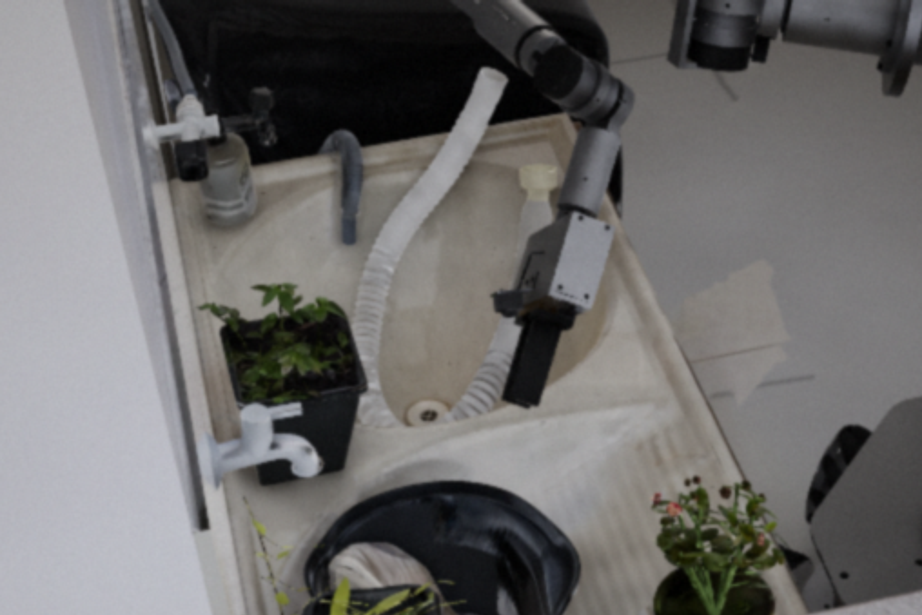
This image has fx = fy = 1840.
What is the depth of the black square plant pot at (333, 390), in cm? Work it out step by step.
Physical size ≈ 23.0 cm
Edge pixels: (260, 284), (336, 471)
Apparent size = sqrt((336 - 260)^2 + (471 - 284)^2) = 202 px
Depth = focal length * physical size / apparent size = 1840 * 23.0 / 202 = 209.5 cm
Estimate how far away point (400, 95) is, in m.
2.577
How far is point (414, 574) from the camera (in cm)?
195.5
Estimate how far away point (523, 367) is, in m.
1.730
